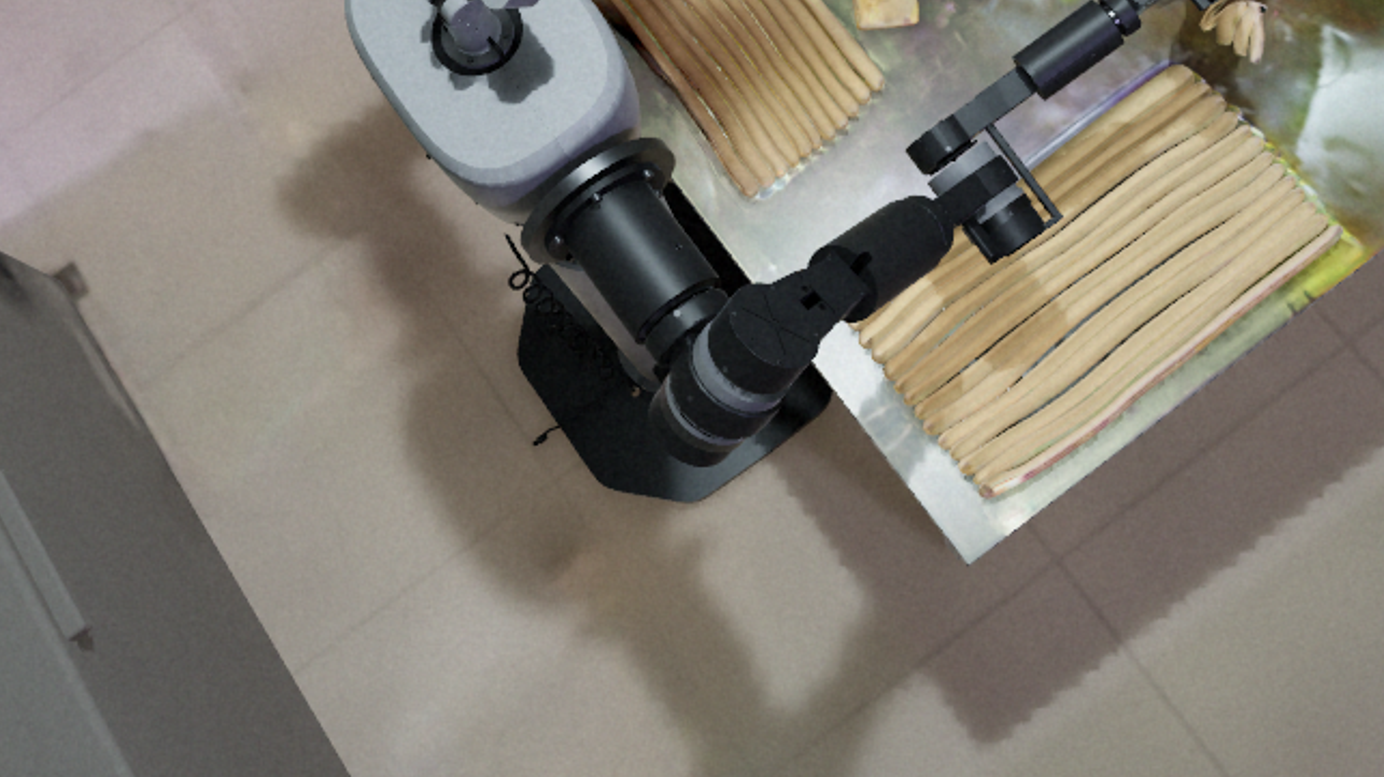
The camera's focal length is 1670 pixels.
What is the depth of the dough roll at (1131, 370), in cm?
202.6
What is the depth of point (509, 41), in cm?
161.0
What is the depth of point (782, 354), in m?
1.50
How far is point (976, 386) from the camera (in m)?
2.03
